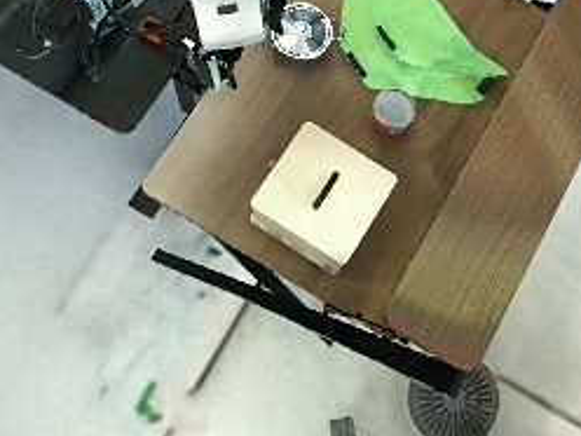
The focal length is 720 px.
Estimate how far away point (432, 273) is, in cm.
96.9
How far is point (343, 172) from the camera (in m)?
1.015
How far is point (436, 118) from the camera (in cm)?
117.6
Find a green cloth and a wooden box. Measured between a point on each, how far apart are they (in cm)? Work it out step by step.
Green cloth: pixel (436, 59), depth: about 119.6 cm
Wooden box: pixel (347, 195), depth: about 100.6 cm
Difference across the image: about 26.0 cm
Depth difference = 119.6 - 100.6 = 19.0 cm
Distance = sqrt(difference across the image^2 + depth difference^2) = sqrt(26.0^2 + 19.0^2) = 32.2 cm
